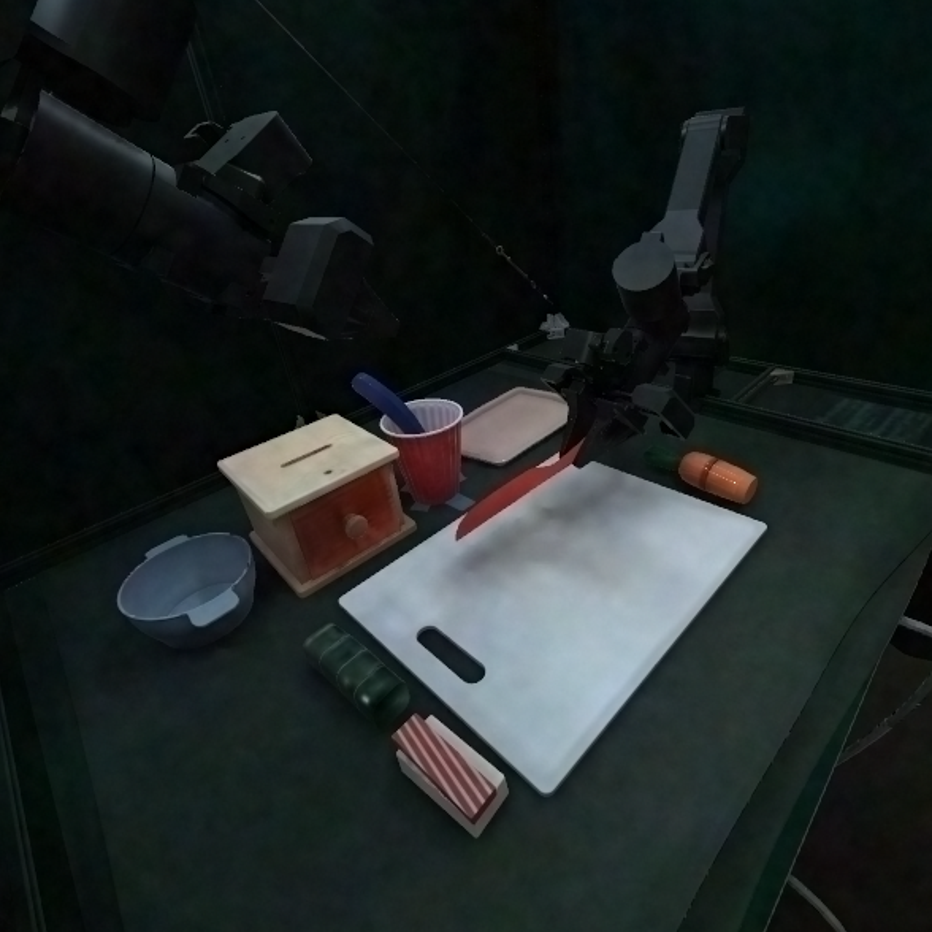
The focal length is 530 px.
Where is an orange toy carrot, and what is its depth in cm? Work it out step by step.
Location: (731, 488)
Edge pixels: (650, 447), (754, 494)
Size in the image = √((754 − 650)² + (494 − 447)²) = 114 px
Real size ≈ 14.2 cm
Depth = focal length × real size / size in the image = 530 × 14.2 / 114 = 66.0 cm
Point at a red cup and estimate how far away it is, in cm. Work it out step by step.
Location: (438, 452)
Edge pixels: (421, 399), (421, 504)
Size in the image = 504 − 399 = 105 px
Real size ≈ 13.4 cm
Depth = focal length × real size / size in the image = 530 × 13.4 / 105 = 67.6 cm
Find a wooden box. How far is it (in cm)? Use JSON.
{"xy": [309, 523], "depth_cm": 53.2}
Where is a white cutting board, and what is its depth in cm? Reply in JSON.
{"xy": [604, 585], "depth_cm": 51.8}
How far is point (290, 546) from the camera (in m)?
0.531
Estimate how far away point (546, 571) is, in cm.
54.3
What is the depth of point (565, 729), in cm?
39.5
